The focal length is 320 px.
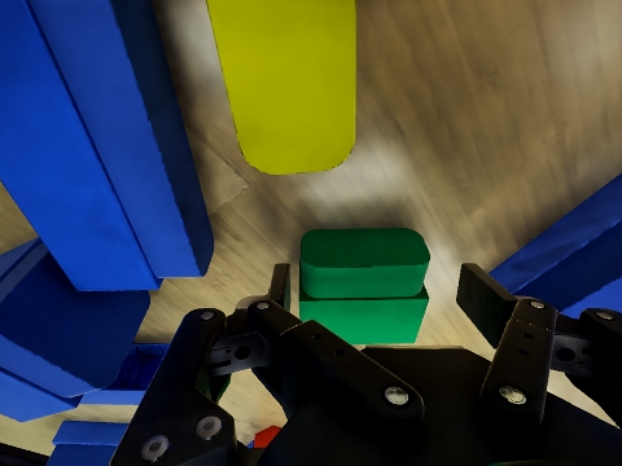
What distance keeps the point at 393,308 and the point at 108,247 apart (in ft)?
0.428

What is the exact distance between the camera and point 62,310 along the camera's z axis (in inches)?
5.61

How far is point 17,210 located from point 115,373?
3.69 inches

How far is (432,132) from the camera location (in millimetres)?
137

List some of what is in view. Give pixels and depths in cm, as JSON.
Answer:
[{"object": "green block", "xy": [386, 267], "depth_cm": 14.4}, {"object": "blue block", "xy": [78, 342], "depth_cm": 14.4}]

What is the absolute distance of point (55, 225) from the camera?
125 millimetres

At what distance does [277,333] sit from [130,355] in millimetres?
191

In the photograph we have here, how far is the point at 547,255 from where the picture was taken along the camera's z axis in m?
0.163

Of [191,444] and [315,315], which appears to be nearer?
[191,444]

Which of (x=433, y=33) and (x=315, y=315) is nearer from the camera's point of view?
(x=433, y=33)

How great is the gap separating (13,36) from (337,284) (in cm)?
13.6

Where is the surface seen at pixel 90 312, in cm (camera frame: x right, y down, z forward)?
(-10.6, 3.8, 15.4)

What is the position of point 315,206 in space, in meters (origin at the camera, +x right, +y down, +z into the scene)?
(0.002, -0.013, 0.159)

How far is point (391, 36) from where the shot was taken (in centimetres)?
11.5

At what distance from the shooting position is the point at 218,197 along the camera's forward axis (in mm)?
155

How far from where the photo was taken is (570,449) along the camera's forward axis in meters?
0.066

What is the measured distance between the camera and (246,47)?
64 millimetres

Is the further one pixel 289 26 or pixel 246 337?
pixel 246 337
